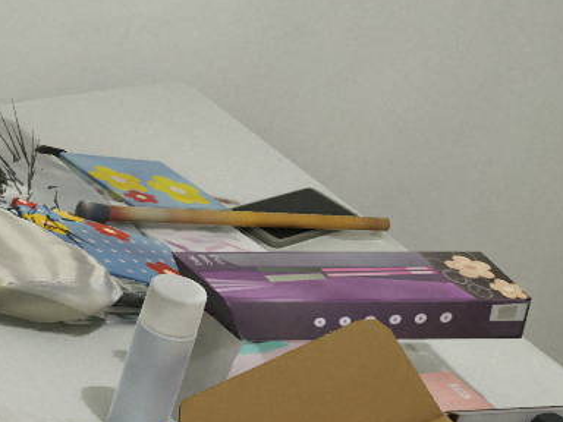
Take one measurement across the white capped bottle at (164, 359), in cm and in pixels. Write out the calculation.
Real span ≈ 5.4 cm
Edges: (129, 348), (185, 366)
Span in pixels = √((185 - 129)² + (366 - 348)²) = 59 px
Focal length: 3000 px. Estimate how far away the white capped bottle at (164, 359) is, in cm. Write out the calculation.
Depth = focal length · real span / span in pixels = 3000 · 5.4 / 59 = 274.6 cm
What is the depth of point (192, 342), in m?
2.681
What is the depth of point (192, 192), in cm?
323.9
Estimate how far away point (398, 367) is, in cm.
259.1
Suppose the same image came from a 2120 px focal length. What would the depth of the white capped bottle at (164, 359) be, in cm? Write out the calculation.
Depth = focal length · real span / span in pixels = 2120 · 5.4 / 59 = 194.0 cm
